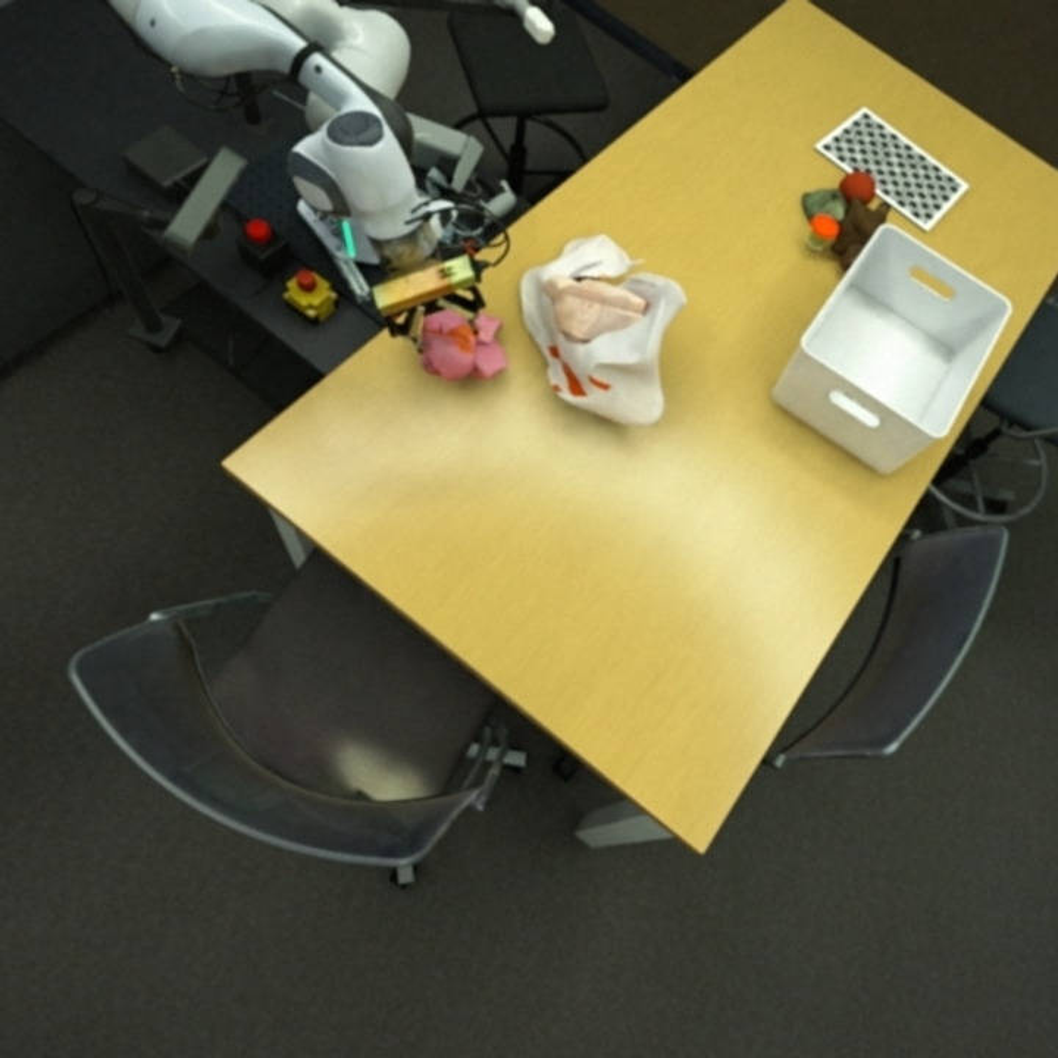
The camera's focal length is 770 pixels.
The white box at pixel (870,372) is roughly 30 cm across.
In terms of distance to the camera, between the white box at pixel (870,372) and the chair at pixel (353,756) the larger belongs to the white box.
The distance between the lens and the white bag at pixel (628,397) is 126 cm.
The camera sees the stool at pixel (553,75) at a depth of 208 cm.
